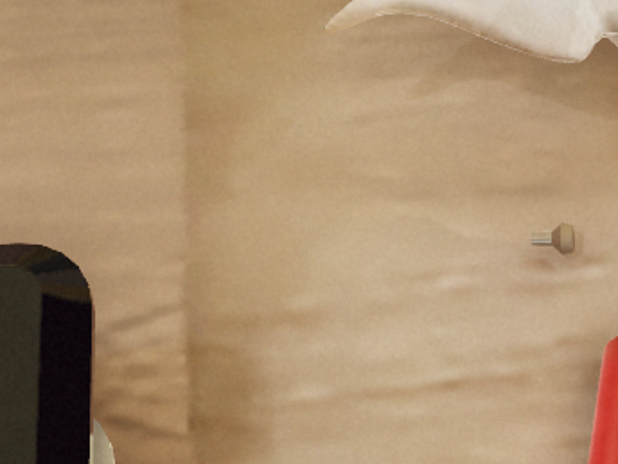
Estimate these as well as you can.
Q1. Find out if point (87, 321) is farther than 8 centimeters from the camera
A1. Yes

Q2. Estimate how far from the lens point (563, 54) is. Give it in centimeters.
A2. I'd estimate 20.4 centimeters.

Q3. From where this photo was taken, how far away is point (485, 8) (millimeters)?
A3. Close to 205 millimeters.

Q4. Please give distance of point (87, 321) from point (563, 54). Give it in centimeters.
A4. It comes to 7.6 centimeters.

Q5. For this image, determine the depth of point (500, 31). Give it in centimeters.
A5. Point (500, 31) sits about 20.5 centimeters away.

